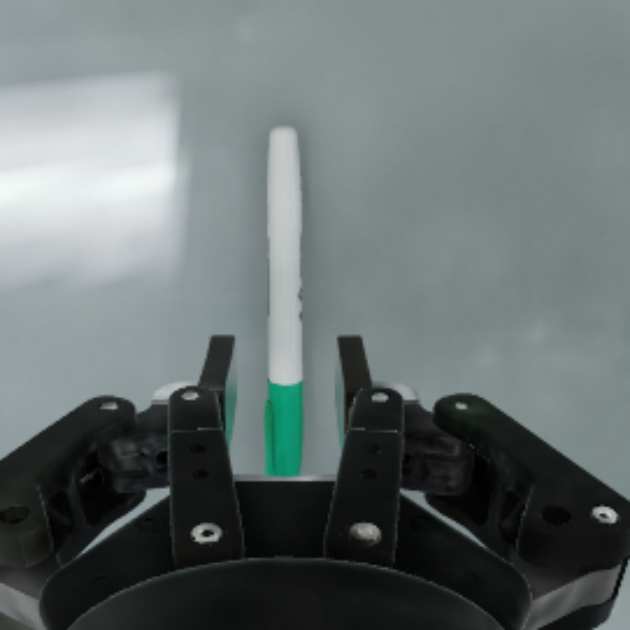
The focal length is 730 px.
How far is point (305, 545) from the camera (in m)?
0.12
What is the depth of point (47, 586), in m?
0.11
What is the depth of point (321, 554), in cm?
12.0
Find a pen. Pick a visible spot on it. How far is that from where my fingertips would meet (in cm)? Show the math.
Where the fingertips would meet: pixel (286, 367), depth ≈ 21.7 cm
Pen: pixel (277, 331), depth ≈ 24.1 cm
Ahead = object depth - fingertip depth = 24.1 - 21.7 = 2.4 cm
Right of the fingertips ≈ -0.3 cm
Down from the fingertips ≈ -1.0 cm
Straight-line distance = √(ahead² + right² + down²) = √(2.4² + (-0.3)² + (-1.0)²) = 2.6 cm
